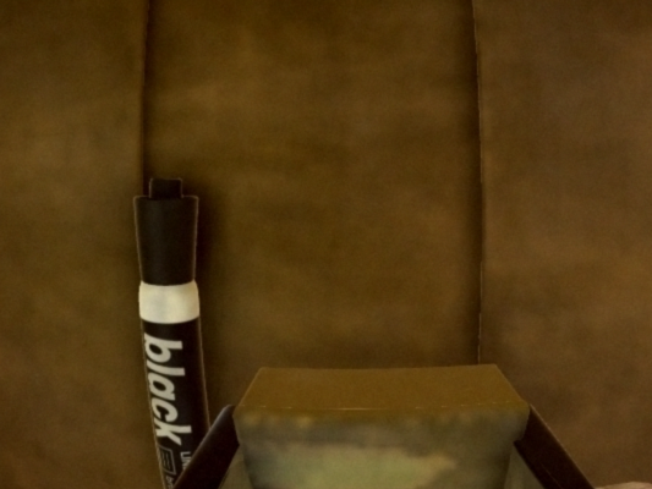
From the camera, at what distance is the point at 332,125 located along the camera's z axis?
4.95 inches

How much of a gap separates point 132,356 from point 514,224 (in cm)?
12.4

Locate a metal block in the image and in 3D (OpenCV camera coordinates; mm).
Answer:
(326, 479), at (-1, 37, 66)

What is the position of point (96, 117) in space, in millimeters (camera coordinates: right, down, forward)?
(-74, -38, 131)

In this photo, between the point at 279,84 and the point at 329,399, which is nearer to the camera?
the point at 329,399

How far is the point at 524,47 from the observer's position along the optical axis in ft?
0.365

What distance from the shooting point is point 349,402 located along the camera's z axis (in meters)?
0.066

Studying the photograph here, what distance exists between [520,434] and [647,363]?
0.093 metres

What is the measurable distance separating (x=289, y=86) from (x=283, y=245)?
0.046 meters

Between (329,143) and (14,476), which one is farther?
(14,476)

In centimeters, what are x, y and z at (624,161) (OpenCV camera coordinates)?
(8.6, -2.2, 11.2)

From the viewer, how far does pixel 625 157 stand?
0.111 m

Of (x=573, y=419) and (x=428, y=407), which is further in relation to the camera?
(x=573, y=419)

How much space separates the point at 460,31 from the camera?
0.384 ft

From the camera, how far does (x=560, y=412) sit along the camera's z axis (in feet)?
0.408

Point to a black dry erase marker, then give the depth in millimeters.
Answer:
(162, 350), 119 millimeters

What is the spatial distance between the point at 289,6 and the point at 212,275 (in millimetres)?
83

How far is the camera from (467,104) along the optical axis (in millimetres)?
120

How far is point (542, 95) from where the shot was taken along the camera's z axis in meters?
0.113
